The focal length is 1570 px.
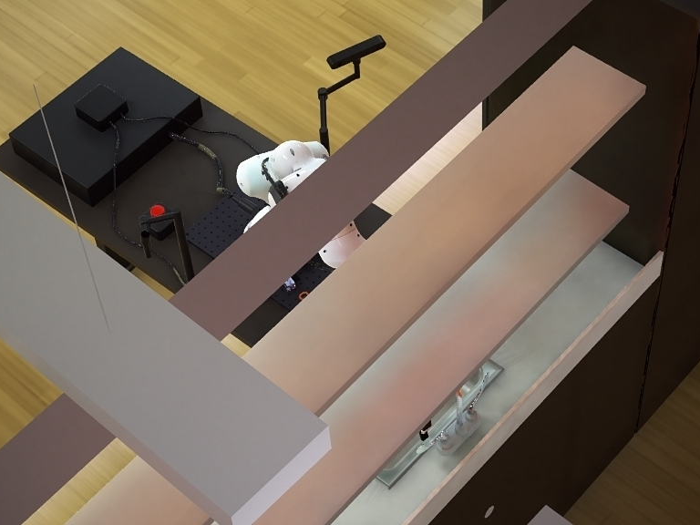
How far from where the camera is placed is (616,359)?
14.741 feet

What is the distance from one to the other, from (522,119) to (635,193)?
81.7 cm

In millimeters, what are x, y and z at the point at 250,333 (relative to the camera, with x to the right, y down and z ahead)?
(-279, 197, 4379)

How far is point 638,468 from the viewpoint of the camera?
500.5 cm

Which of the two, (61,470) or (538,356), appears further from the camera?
(538,356)

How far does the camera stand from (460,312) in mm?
3737

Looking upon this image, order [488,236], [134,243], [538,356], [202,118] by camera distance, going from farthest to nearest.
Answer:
[202,118] → [134,243] → [538,356] → [488,236]

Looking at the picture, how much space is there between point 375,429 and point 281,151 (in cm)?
80.2

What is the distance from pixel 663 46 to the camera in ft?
12.407

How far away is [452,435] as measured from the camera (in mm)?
4088

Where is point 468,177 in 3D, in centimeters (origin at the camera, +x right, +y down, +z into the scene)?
(25.8, -18.6, 343.1)

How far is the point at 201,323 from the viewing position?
7.975 ft

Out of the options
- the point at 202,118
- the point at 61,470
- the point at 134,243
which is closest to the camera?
the point at 61,470

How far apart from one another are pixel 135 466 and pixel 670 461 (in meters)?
2.458

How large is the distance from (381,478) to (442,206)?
95.6 cm

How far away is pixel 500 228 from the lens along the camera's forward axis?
3.343 m

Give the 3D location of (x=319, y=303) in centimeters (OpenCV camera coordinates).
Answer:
(-6.3, 8.4, 324.7)

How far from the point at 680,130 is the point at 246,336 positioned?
1.310m

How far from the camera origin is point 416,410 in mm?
3583

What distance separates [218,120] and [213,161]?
0.170 m

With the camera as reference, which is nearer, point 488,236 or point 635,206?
point 488,236

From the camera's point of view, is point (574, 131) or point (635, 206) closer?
point (574, 131)

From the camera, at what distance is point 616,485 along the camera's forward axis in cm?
497.3
